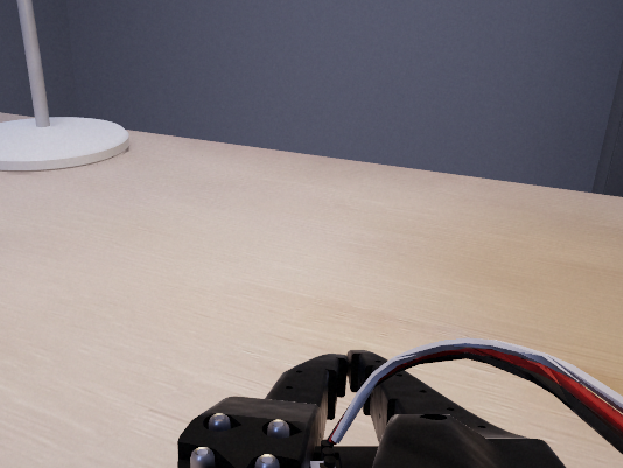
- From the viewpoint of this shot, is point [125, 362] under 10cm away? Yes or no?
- No
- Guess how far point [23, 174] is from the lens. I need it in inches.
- About 20.0in
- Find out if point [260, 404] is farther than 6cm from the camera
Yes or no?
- Yes
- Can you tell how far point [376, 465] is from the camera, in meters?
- About 0.093m
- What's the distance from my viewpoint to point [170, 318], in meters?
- About 0.306m
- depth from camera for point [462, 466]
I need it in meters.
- About 0.093m
